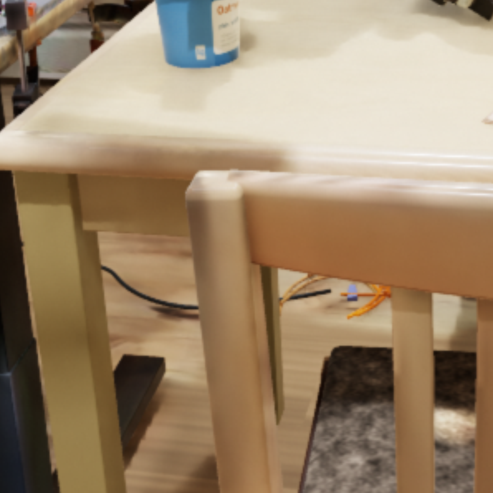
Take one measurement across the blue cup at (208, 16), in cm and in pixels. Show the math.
Physical size ≈ 7.7 cm
Endpoints: (159, 18), (239, 16)
Size in pixels = √((239 - 159)² + (18 - 16)²) = 80 px
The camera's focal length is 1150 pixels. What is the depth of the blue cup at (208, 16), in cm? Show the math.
Distance from the camera = focal length · physical size / size in pixels = 1150 · 7.7 / 80 = 110.7 cm
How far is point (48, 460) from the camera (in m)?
1.441
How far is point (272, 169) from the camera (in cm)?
90.4
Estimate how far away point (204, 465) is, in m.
1.754
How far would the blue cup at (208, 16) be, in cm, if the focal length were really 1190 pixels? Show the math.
Distance from the camera = focal length · physical size / size in pixels = 1190 · 7.7 / 80 = 114.5 cm
